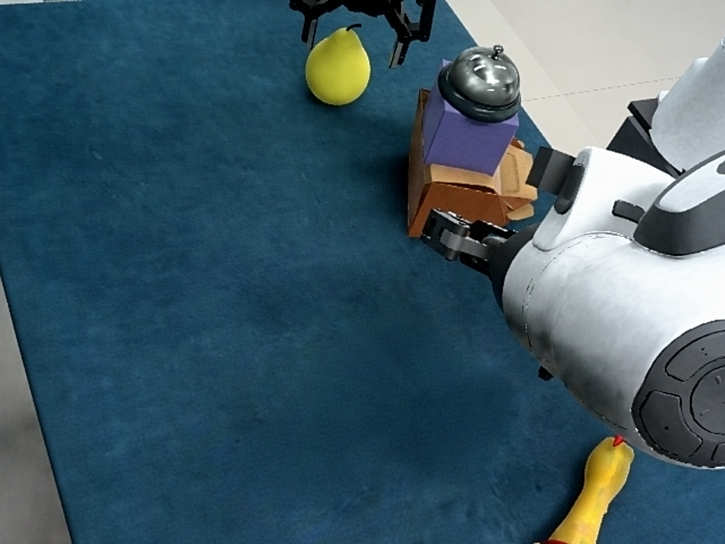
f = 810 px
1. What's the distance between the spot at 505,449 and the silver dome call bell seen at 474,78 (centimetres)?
32.8 cm.
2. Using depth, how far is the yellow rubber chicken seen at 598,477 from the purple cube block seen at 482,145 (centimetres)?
31.5 cm.
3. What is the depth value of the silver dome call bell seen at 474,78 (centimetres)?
71.7 cm.
